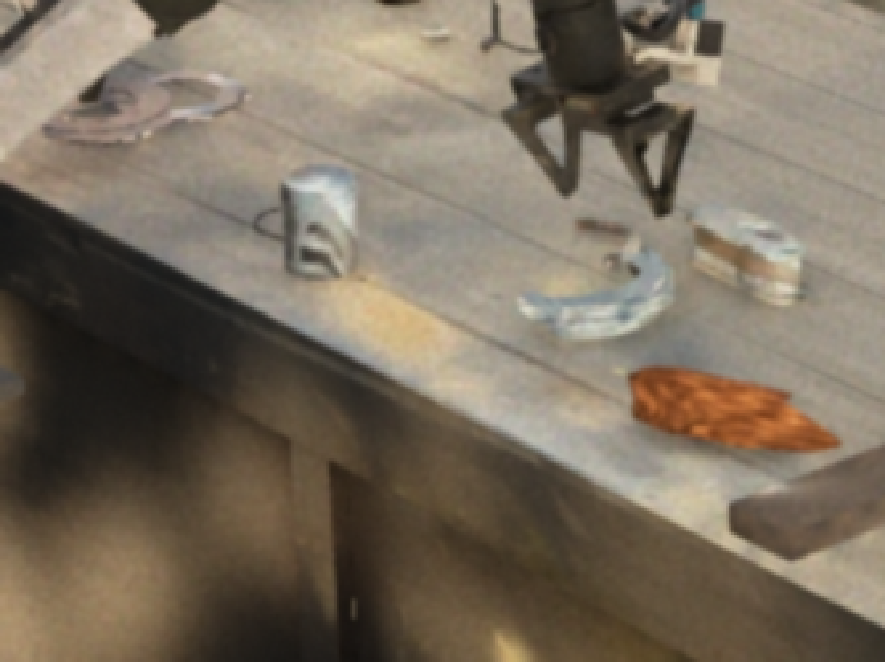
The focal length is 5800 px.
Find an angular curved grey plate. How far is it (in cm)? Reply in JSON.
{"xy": [605, 324], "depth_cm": 400.1}
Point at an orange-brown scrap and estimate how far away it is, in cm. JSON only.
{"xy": [669, 390], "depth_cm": 384.9}
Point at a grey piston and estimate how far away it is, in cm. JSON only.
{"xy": [311, 250], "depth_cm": 410.0}
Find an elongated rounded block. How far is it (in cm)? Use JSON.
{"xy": [732, 234], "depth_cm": 409.4}
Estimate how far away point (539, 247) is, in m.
4.163
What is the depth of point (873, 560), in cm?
368.1
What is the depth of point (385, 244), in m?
4.170
